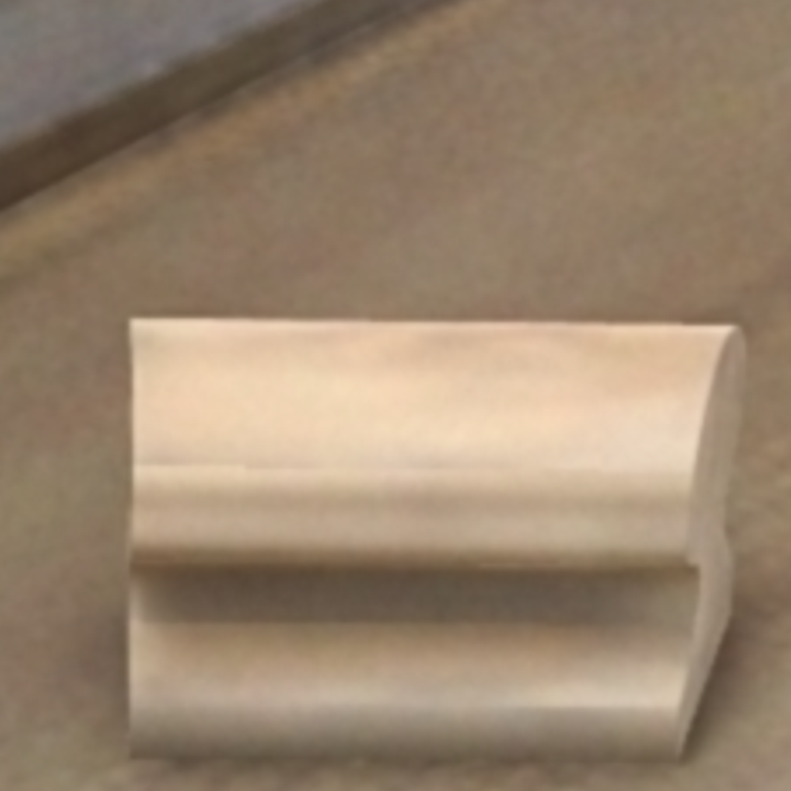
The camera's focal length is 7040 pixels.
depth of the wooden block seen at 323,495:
0.573 m
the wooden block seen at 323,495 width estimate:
0.037 m
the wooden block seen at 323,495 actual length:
0.052 m
